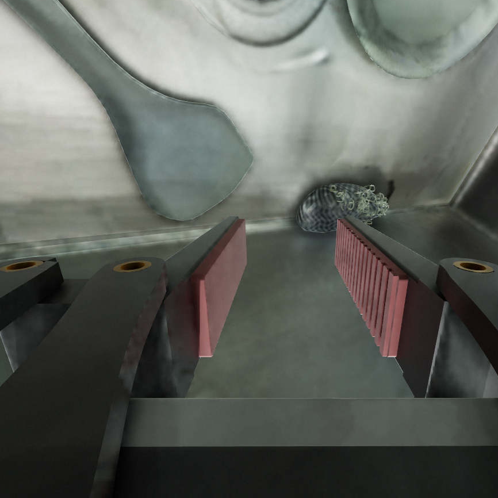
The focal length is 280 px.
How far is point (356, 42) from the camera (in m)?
0.227
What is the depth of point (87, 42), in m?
0.155
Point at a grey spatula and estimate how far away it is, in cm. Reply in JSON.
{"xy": [181, 167], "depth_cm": 22.1}
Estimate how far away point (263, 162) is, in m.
0.258
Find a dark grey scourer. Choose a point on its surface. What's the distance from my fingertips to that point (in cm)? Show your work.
Where the fingertips would meet: at (291, 241), depth: about 13.0 cm
Dark grey scourer: at (340, 199), depth: about 28.8 cm
Ahead = object depth - fingertip depth = 28.8 - 13.0 = 15.8 cm
Right of the fingertips: about 5.4 cm
Down from the fingertips: about -5.2 cm
Straight-line distance = sqrt(ahead^2 + right^2 + down^2) = sqrt(15.8^2 + 5.4^2 + (-5.2)^2) = 17.5 cm
